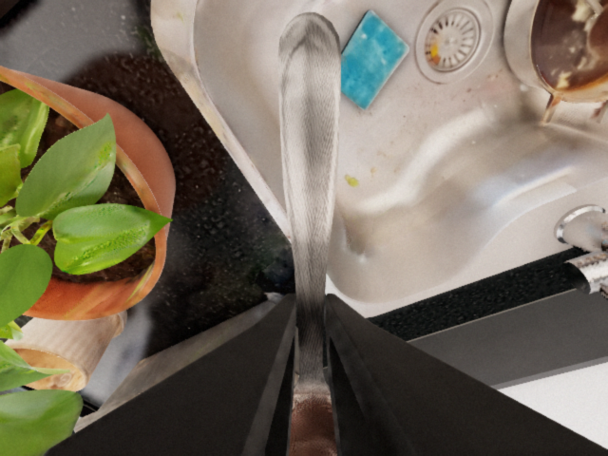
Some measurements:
camera range to the spot at pixel [201, 254] = 357 millimetres.
depth order the blue sponge at [365, 56] vs the silver metal spoon at [317, 144] - farther = The blue sponge.
less depth (the spot at pixel [199, 4] vs the spot at pixel [573, 76]) = The spot at pixel [199, 4].
which nearer the spot at pixel [424, 330] vs the spot at pixel [491, 239] = The spot at pixel [491, 239].
the spot at pixel [405, 116] observed depth = 475 millimetres.
